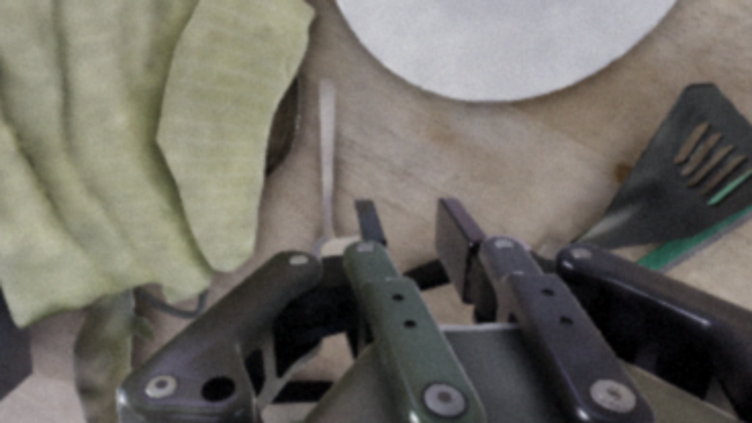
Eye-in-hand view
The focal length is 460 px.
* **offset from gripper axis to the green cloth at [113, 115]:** 13 cm left / 3 cm up
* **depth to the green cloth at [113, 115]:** 23 cm
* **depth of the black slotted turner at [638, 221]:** 24 cm
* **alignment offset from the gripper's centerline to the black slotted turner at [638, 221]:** 14 cm right / 3 cm down
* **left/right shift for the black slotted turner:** 14 cm right
